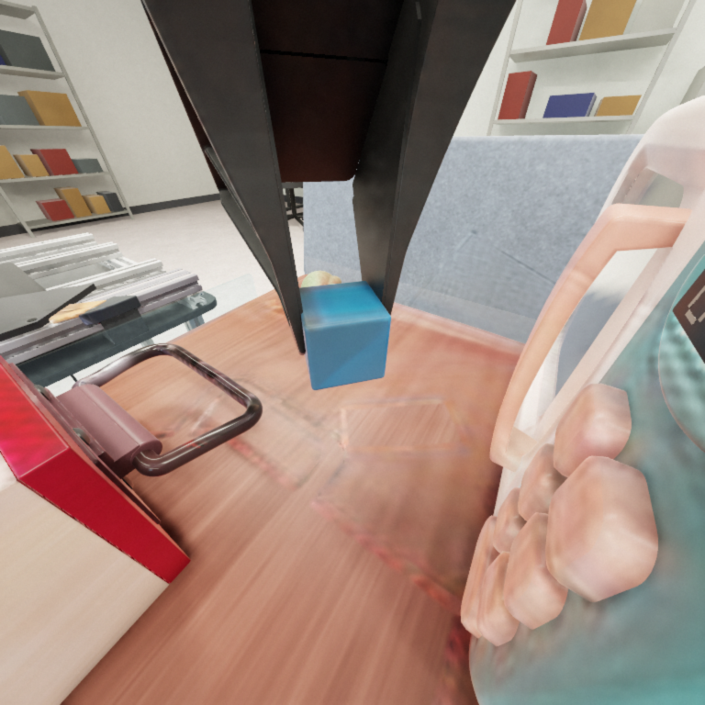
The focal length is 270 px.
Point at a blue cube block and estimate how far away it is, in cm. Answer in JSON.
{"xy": [358, 325], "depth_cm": 9.3}
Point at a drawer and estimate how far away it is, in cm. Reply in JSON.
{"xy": [67, 517], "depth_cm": 7.0}
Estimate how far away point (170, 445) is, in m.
0.161
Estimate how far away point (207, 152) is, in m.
0.094
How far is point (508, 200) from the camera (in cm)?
27.8
